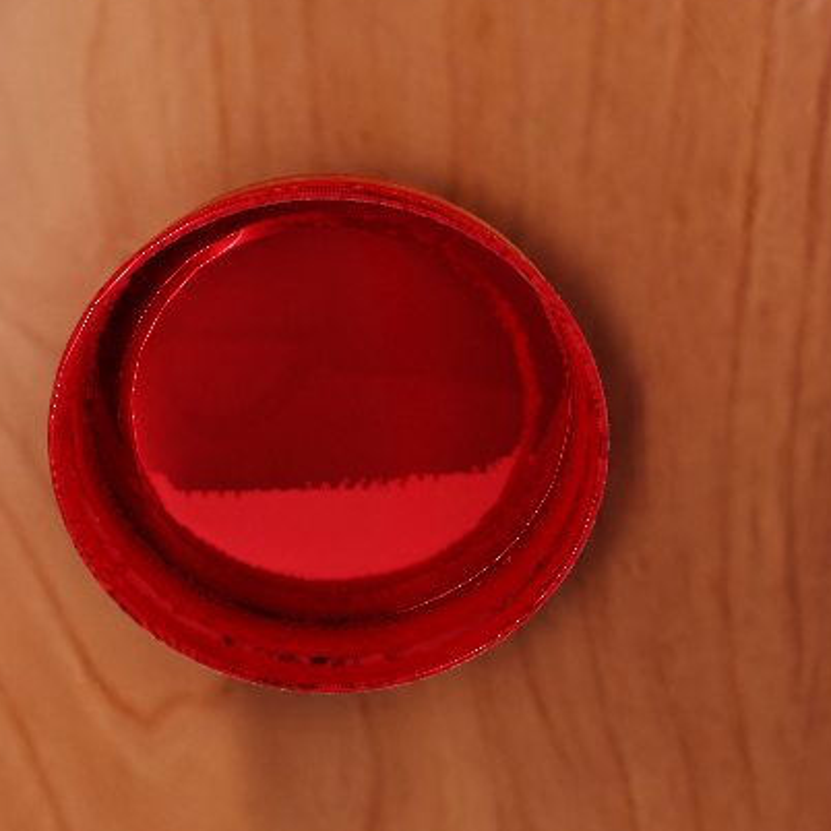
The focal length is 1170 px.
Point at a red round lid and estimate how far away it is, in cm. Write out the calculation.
Location: (352, 464)
Endpoints: (115, 603), (540, 272)
Apparent span = sqrt((540 - 115)^2 + (603 - 272)^2) = 539 px
Actual span ≈ 6.6 cm
Distance from the camera = focal length * actual span / apparent span = 1170 * 6.6 / 539 = 14.3 cm
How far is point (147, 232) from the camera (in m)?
0.140
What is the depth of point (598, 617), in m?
0.160
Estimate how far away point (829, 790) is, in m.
0.170
